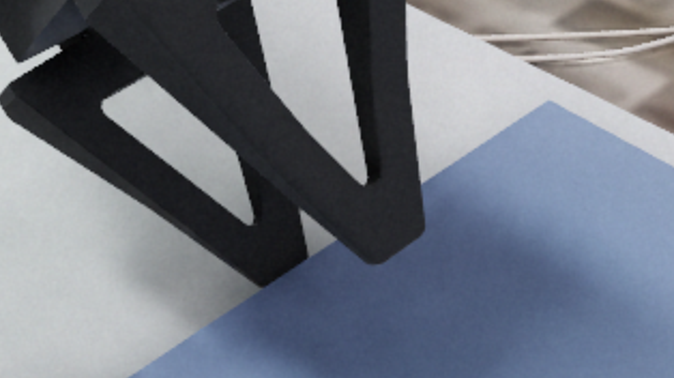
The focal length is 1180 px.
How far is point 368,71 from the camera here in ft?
0.767

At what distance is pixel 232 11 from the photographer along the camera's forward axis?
0.966ft

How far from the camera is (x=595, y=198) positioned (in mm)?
298

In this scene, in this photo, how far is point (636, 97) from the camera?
5.148ft

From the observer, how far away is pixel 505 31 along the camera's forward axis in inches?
67.12

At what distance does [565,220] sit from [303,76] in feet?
0.354

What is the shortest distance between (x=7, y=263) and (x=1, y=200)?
0.027m

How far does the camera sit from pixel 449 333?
0.875ft

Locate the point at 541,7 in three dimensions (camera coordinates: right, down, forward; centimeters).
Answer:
(29.6, -26.2, 174.3)

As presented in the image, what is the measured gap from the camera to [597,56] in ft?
5.365

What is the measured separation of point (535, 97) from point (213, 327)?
130mm

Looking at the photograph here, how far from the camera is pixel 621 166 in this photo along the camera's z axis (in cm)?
30.6

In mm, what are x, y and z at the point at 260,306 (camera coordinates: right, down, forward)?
(-18, 28, 276)

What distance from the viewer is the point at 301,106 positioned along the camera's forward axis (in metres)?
0.354

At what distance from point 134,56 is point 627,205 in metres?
0.138

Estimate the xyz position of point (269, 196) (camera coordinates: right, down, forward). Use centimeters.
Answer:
(-1.7, 0.2, 28.8)
